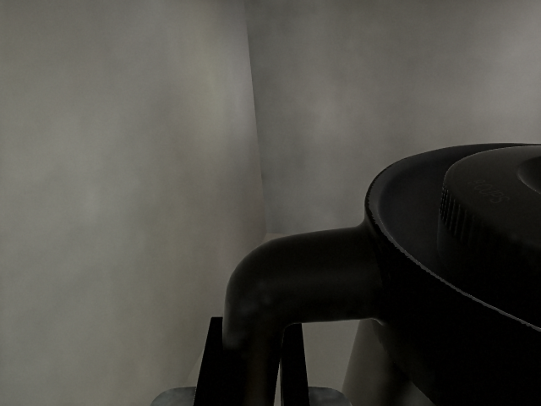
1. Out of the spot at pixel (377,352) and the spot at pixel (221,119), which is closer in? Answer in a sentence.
The spot at pixel (377,352) is in front.
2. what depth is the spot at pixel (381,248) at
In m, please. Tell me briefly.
0.105 m, roughly.
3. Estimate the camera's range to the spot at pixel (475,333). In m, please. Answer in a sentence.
It's roughly 0.081 m from the lens.
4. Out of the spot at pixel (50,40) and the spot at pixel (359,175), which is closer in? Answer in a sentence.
The nearer one is the spot at pixel (50,40).
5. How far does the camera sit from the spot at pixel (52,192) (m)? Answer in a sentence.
I'd say 0.179 m.
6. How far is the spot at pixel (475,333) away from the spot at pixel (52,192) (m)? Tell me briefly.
Estimated: 0.168 m.
